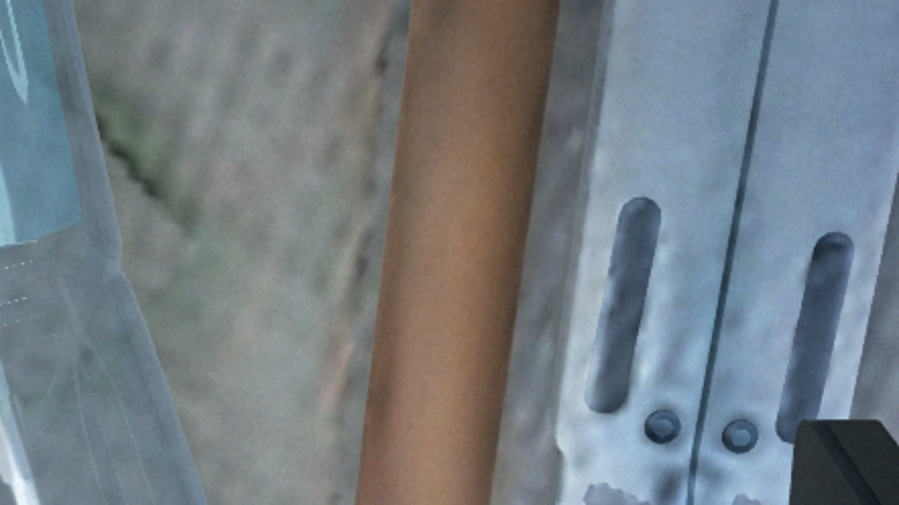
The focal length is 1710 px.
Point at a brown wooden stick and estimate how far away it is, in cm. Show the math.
Location: (452, 68)
Endpoints: (372, 337), (512, 354)
Apparent size = sqrt((512 - 372)^2 + (354 - 337)^2) = 141 px
Physical size: about 2.9 cm
Distance = focal length * physical size / apparent size = 1710 * 2.9 / 141 = 35.2 cm
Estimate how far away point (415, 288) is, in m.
0.338
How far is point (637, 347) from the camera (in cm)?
35.3
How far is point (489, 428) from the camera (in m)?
0.351
